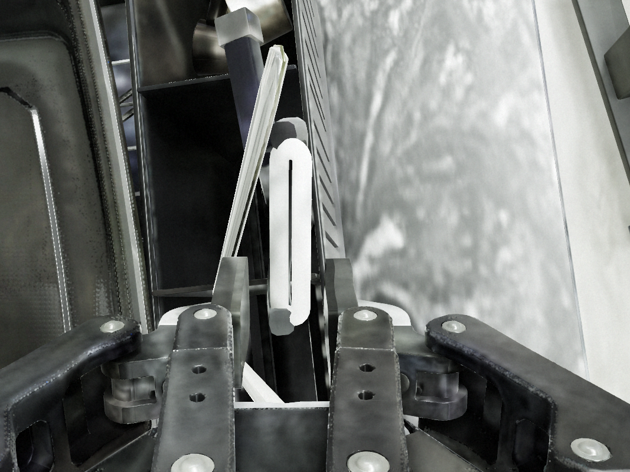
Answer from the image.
Please determine how far apart the surface at (539, 11) and the translucent utensil at (245, 187) are.
a) 40.9 centimeters
b) 121.6 centimeters
c) 23.7 centimeters
d) 70.5 centimeters
b
Please determine how far apart the surface at (315, 270) and the surface at (80, 48) are.
a) 28.9 centimeters
b) 17.7 centimeters
b
Please determine how far apart the surface at (498, 288) and the surface at (403, 298) are.
a) 5.1 centimeters
b) 10.9 centimeters
c) 2.4 centimeters
a
